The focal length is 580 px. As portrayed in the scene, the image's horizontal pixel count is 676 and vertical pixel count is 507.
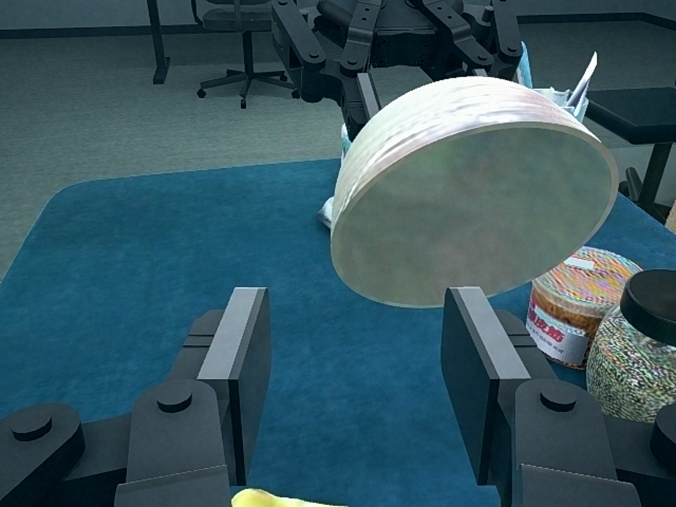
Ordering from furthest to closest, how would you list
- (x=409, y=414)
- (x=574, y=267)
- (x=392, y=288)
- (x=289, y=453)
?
(x=574, y=267) → (x=409, y=414) → (x=289, y=453) → (x=392, y=288)

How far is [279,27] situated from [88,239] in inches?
16.36

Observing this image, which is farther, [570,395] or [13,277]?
[13,277]

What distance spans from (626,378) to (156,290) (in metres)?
0.397

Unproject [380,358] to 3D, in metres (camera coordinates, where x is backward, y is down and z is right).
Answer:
(-0.467, 0.084, 0.034)

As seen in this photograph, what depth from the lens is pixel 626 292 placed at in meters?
0.373

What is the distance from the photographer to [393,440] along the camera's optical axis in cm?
39.6

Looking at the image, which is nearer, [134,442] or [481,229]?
[134,442]

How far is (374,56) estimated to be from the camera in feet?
1.022

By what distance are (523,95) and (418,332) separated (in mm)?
313

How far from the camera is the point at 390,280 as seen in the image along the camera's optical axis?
280 millimetres

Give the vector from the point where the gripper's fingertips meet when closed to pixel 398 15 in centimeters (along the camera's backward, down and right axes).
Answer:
(-18.5, -14.5, 2.8)

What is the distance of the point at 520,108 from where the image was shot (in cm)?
20.0

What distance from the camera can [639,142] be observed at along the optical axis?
1.828m

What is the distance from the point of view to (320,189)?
0.739m

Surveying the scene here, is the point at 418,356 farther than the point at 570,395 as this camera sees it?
Yes

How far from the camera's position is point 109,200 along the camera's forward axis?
71.1 centimetres

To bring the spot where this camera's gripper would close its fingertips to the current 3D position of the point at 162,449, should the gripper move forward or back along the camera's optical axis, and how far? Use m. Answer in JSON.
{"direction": "back", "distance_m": 0.050}

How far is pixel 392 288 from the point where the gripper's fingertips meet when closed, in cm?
15.4

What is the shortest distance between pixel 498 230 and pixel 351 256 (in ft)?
0.262

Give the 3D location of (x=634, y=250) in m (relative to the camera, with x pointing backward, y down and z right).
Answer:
(-0.611, -0.003, 0.310)

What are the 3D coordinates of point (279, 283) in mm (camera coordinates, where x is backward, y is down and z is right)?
(-558, 29, -56)

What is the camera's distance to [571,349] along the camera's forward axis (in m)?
0.445

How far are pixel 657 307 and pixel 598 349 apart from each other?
5.3 cm

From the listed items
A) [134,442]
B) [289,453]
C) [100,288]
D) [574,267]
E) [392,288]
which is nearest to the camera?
[134,442]

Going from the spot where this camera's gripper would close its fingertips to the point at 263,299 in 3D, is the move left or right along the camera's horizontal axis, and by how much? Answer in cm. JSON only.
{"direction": "left", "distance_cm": 2.0}

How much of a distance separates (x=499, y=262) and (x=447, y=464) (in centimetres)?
16.2
